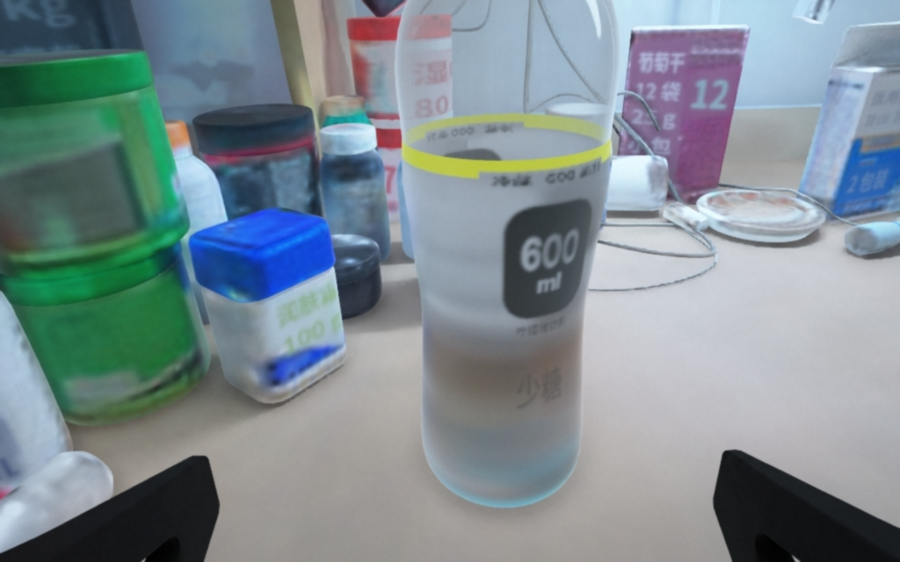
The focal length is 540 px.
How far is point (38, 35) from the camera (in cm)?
38.1
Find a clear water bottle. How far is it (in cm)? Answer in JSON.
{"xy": [484, 234], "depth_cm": 16.6}
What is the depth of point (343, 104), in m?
0.45
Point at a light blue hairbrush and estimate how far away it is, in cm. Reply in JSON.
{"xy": [882, 236], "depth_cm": 41.9}
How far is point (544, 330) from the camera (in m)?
0.19
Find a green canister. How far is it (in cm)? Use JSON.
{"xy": [114, 191], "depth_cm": 24.2}
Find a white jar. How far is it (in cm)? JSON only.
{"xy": [270, 365], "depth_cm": 27.9}
